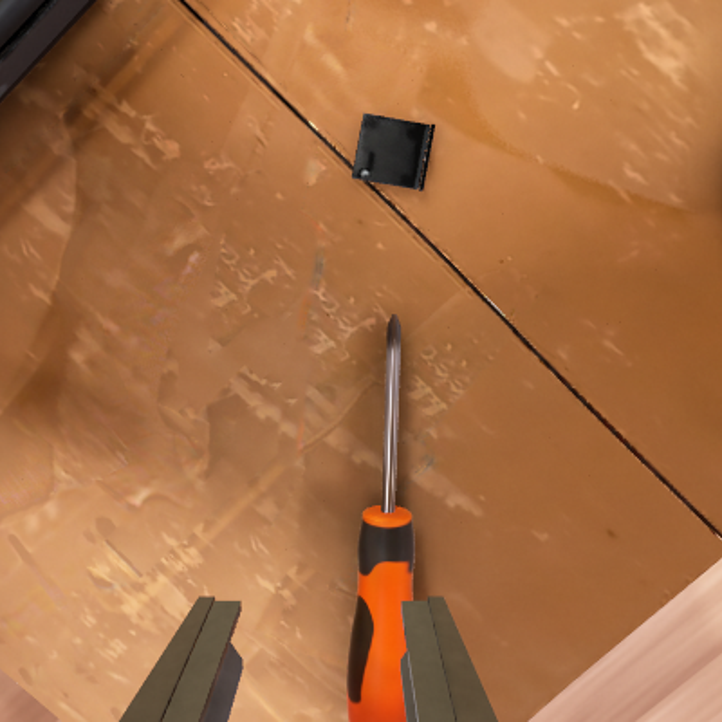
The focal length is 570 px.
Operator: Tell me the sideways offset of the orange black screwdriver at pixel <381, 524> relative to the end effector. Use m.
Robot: My estimate is 0.020 meters to the right.
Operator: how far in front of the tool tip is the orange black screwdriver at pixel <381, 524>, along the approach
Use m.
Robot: Something like 0.051 meters.
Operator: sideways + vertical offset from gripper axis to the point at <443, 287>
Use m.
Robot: The gripper should go 0.044 meters to the right and 0.097 meters up.
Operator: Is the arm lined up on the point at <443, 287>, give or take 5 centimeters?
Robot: no
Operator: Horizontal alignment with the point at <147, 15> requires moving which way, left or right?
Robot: From what I can see, left.
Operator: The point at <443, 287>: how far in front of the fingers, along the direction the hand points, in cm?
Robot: Around 7.1 centimeters forward.
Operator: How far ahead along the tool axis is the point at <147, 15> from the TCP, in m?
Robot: The point at <147, 15>: 0.071 meters.
